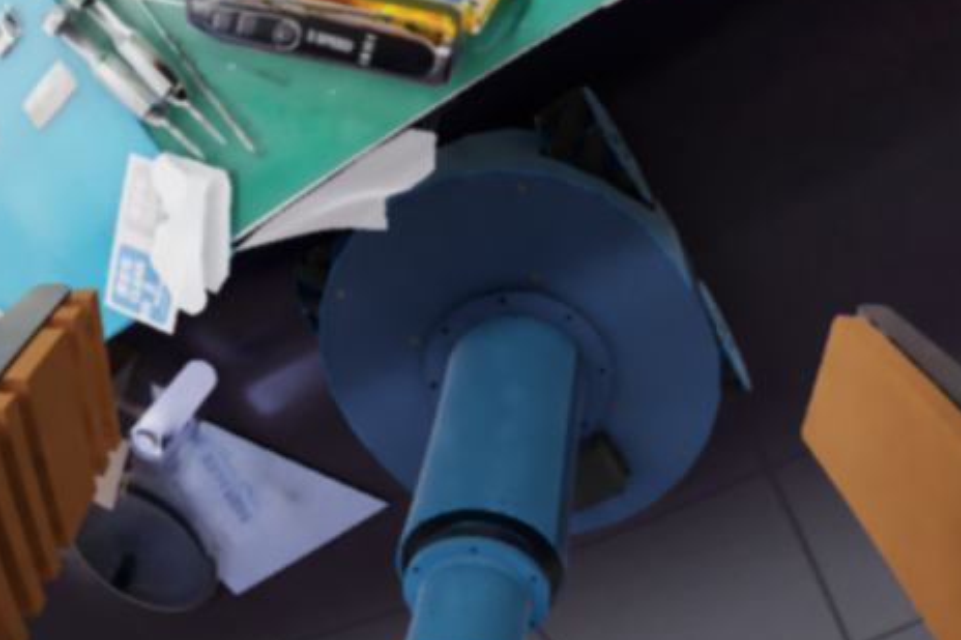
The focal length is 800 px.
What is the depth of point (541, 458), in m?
0.78
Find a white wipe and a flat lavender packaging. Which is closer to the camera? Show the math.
White wipe: at (195, 249), depth ≈ 38.6 cm
Flat lavender packaging: at (259, 531), depth ≈ 166.1 cm
Compare the depths: 38.6 < 166.1
Answer: white wipe
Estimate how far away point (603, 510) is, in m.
1.13
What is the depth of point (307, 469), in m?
1.55
